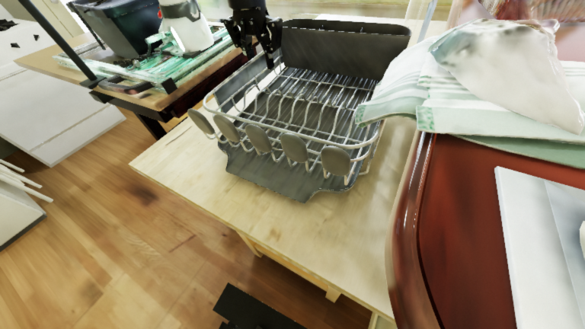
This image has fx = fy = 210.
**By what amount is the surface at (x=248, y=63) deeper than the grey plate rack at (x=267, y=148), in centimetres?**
The front-to-back separation from the grey plate rack at (x=267, y=148) back to the surface at (x=248, y=63) is 14.8 cm.

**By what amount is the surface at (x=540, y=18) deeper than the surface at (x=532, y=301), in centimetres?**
The front-to-back separation from the surface at (x=532, y=301) back to the surface at (x=540, y=18) is 22.9 cm.

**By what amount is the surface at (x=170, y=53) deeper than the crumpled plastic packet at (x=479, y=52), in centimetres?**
The front-to-back separation from the crumpled plastic packet at (x=479, y=52) back to the surface at (x=170, y=53) is 53.7 cm.

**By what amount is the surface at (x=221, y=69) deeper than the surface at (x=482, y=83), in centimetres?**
The front-to-back separation from the surface at (x=482, y=83) back to the surface at (x=221, y=69) is 59.6 cm.

